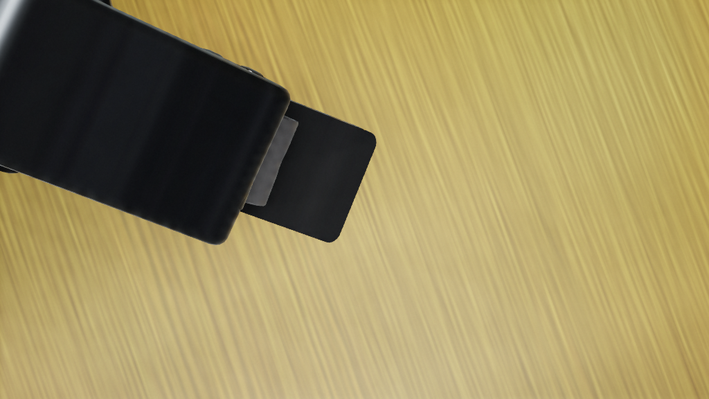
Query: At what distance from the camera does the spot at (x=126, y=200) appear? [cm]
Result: 30.4 cm
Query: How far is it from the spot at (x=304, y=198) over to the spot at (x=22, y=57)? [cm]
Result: 8.8 cm
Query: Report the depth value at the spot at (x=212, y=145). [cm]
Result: 31.1 cm
